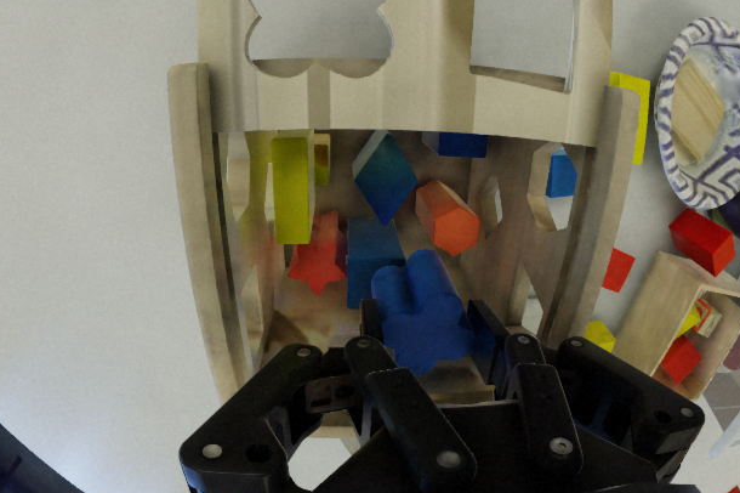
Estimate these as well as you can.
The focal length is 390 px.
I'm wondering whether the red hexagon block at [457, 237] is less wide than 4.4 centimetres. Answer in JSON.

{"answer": true}

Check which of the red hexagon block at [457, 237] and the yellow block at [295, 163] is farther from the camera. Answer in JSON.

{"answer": "red hexagon block"}

